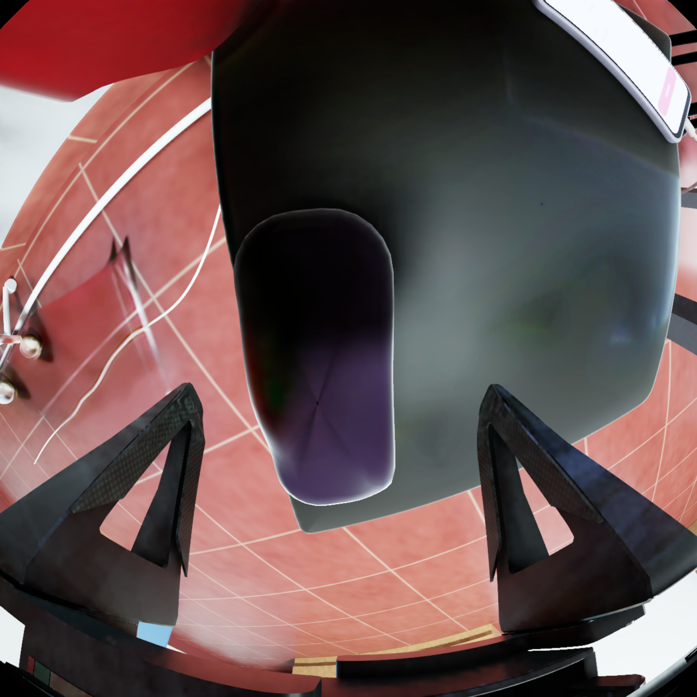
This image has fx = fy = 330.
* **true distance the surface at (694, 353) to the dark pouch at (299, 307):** 434 millimetres.
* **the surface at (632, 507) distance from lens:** 42 millimetres.
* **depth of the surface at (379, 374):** 176 millimetres.
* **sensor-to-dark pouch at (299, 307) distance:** 151 millimetres.
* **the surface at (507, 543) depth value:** 76 millimetres.
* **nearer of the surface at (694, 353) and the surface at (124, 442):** The surface at (124, 442).
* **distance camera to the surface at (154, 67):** 90 millimetres.
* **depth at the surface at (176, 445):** 92 millimetres.
